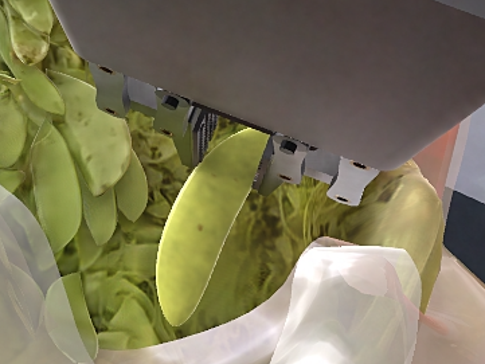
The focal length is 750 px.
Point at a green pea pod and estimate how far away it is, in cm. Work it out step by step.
Pixel: (191, 241)
Edge pixels: (161, 308), (242, 130)
Size in the image = sqrt((242 - 161)^2 + (308 - 130)^2) = 196 px
Actual size ≈ 7.8 cm
Distance from the camera = focal length * actual size / size in the image = 750 * 7.8 / 196 = 29.8 cm
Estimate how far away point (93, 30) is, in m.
0.169
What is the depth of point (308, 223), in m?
0.410
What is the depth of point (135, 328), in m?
0.368
